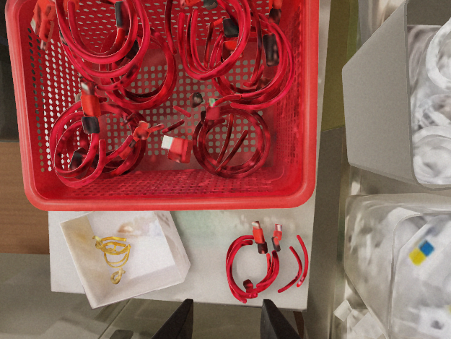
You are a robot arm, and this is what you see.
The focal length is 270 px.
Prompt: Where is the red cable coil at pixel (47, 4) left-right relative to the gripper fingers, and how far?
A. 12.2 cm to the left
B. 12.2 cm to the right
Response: A. 12.2 cm to the left

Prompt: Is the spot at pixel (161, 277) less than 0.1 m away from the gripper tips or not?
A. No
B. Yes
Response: A. No

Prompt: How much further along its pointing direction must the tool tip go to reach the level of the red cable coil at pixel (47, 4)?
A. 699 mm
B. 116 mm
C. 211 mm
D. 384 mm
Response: B. 116 mm

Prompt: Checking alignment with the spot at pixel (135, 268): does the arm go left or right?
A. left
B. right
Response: A. left

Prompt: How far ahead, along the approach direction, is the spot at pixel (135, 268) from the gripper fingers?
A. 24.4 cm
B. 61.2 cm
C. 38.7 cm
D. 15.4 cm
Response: D. 15.4 cm

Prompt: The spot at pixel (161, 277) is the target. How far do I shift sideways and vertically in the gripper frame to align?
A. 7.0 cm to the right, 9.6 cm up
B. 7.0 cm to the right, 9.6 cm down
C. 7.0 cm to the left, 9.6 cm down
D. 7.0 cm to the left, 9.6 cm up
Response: C. 7.0 cm to the left, 9.6 cm down

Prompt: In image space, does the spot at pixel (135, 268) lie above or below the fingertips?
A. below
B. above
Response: B. above

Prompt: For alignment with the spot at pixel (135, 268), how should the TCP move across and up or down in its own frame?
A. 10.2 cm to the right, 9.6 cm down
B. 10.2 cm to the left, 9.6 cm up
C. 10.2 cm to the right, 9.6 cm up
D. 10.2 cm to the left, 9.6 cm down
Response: D. 10.2 cm to the left, 9.6 cm down

